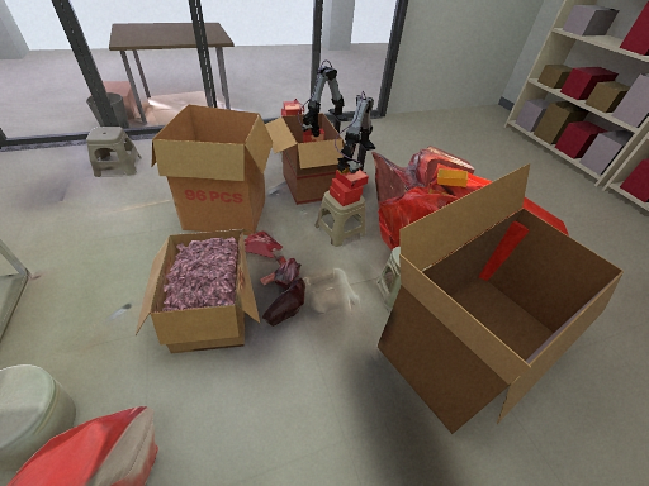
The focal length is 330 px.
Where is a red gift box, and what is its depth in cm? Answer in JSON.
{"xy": [359, 181], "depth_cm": 204.8}
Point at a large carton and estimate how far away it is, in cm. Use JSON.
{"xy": [449, 341], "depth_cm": 123.9}
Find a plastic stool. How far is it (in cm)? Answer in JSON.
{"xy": [107, 137], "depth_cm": 251.8}
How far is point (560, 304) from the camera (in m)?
1.767
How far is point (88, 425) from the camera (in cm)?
114.7
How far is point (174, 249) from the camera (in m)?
1.765
